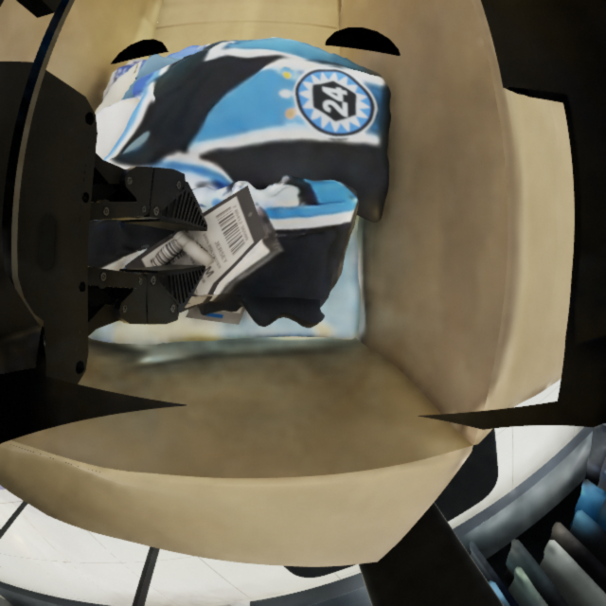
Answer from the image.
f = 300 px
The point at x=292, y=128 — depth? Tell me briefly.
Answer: Close to 0.199 metres.
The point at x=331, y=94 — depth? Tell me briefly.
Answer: Close to 0.200 metres.
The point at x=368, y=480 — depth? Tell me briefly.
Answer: Close to 0.114 metres.
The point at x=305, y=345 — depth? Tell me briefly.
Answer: Close to 0.284 metres.
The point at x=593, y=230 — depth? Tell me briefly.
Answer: Close to 0.011 metres.
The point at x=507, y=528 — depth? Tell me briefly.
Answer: Close to 0.997 metres.
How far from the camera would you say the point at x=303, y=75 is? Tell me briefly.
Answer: Roughly 0.189 metres from the viewpoint.
